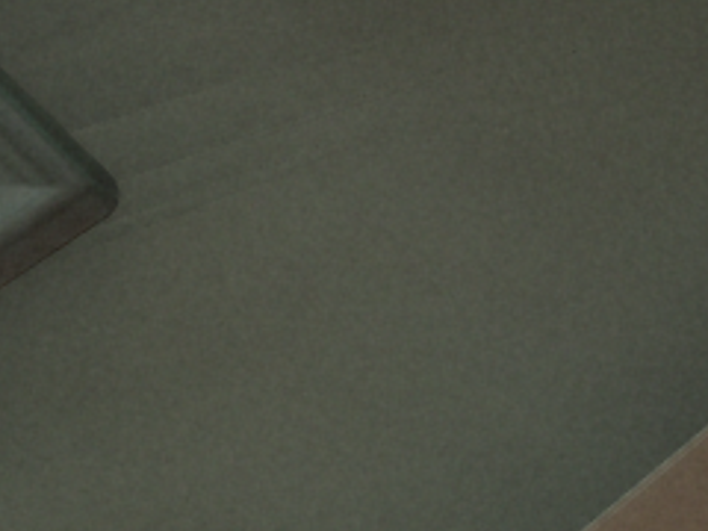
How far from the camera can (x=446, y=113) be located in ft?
1.767

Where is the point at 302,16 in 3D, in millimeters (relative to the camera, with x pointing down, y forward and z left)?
(-49, 545, 10)

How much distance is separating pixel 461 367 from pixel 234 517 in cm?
5.4

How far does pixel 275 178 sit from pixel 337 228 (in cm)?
1.5

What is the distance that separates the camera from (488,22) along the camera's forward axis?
1.816 ft

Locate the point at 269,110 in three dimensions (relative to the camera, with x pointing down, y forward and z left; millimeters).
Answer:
(-30, 531, 16)

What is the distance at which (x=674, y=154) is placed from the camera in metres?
0.543

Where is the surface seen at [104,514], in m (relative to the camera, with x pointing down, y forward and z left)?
(0.043, 0.475, 0.043)

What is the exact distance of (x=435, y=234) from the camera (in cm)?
52.2

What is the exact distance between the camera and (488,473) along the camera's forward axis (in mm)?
495

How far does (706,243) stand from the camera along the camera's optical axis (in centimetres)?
53.3

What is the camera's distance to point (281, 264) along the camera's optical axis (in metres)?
0.511

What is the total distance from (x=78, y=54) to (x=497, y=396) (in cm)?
10.5

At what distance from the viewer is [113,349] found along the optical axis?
494mm

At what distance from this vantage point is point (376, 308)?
0.510 meters
